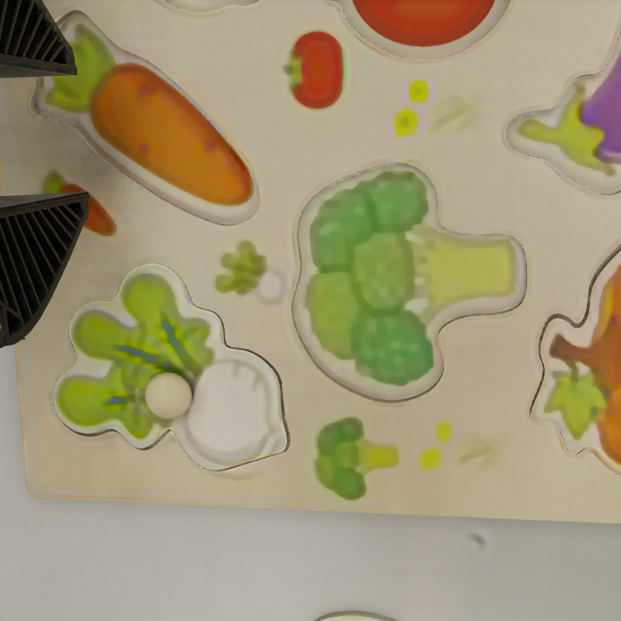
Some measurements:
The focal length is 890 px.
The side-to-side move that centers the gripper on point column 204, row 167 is 2.3 cm to the right.
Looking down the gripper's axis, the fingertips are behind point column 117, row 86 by 5.5 cm.
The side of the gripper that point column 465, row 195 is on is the right.
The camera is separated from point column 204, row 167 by 24.4 cm.
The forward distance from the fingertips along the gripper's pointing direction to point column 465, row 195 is 5.2 cm.
